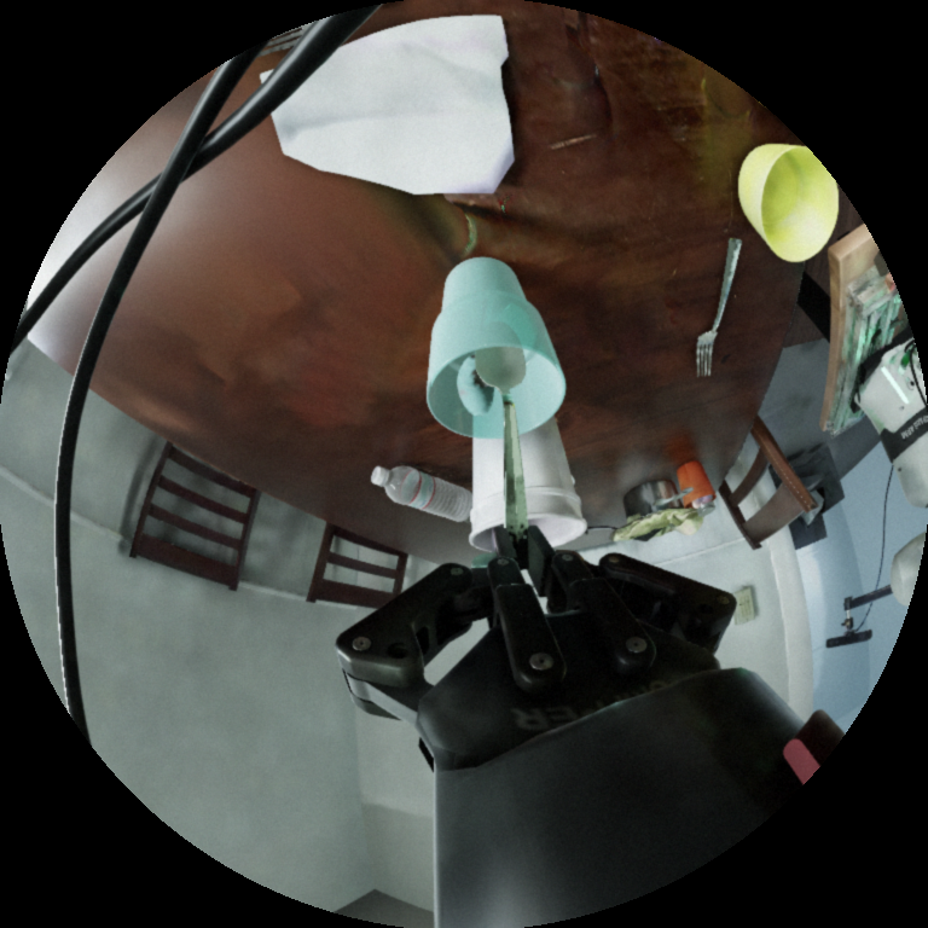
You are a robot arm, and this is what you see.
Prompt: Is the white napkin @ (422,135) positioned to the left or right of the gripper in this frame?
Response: Left

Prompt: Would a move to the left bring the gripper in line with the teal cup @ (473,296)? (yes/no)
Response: Yes

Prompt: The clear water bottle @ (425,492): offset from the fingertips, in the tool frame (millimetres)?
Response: Left by 73 millimetres; down by 78 millimetres; forward by 350 millimetres

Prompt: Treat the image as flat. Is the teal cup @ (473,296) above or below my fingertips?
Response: Above

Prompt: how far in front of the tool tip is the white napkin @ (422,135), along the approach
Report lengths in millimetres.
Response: 32 millimetres

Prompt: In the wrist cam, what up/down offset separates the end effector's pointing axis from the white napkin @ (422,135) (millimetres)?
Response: Up by 269 millimetres

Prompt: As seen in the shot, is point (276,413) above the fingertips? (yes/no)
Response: Yes

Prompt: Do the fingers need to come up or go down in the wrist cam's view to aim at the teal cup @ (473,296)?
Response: Up

